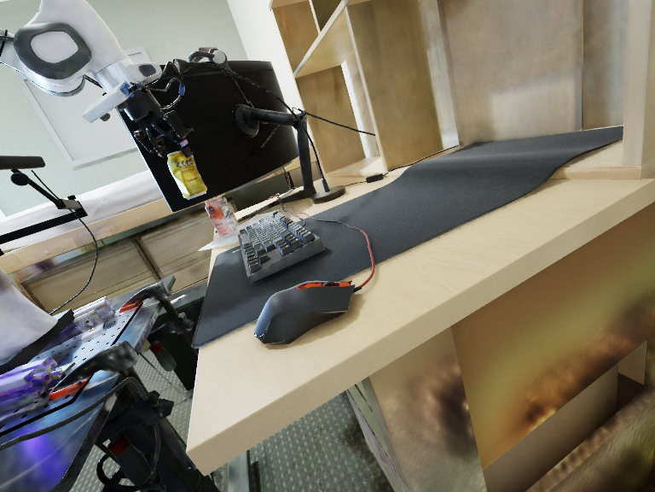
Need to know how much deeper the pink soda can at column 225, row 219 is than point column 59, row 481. Approximately 0.587m
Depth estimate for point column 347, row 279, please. Approximately 0.368m
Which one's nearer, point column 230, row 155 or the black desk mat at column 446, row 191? The black desk mat at column 446, row 191
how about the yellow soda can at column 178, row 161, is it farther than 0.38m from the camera Yep
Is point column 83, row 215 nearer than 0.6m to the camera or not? Nope
